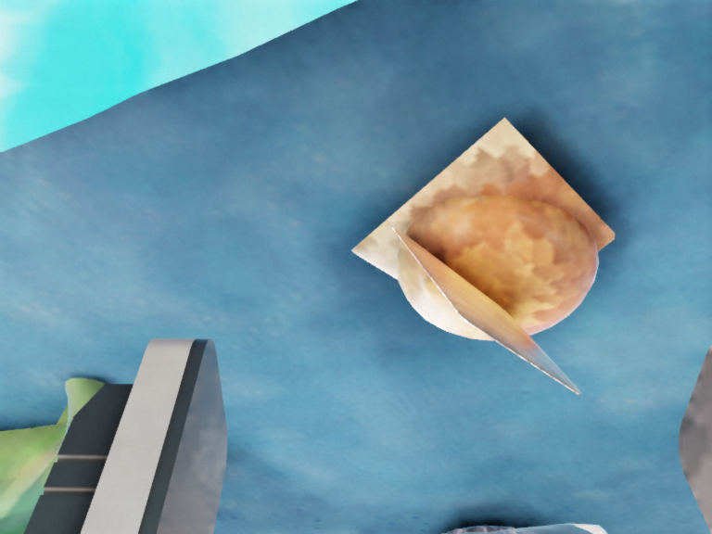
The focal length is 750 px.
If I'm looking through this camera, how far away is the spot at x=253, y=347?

I'd say 14.3 cm.

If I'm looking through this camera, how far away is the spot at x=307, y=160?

I'd say 10.8 cm.

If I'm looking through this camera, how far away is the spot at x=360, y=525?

I'd say 20.8 cm.

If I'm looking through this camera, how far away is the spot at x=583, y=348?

I'd say 14.3 cm.

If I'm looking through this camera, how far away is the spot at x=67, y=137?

I'd say 10.5 cm.

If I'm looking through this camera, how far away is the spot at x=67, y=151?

I'd say 10.7 cm.

